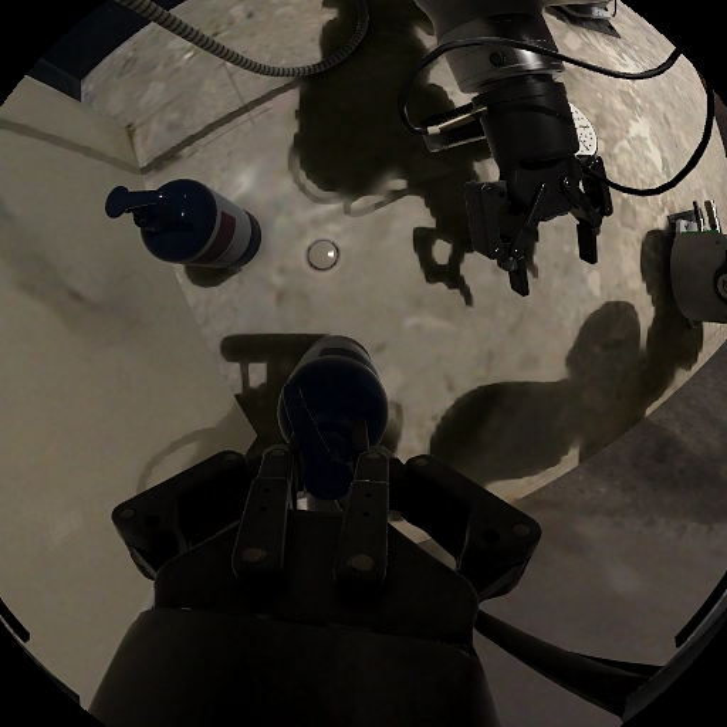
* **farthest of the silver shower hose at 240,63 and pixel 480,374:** Pixel 480,374
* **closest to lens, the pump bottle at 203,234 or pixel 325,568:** Pixel 325,568
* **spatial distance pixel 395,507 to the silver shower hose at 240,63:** 15.4in
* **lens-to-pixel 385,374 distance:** 14.0in
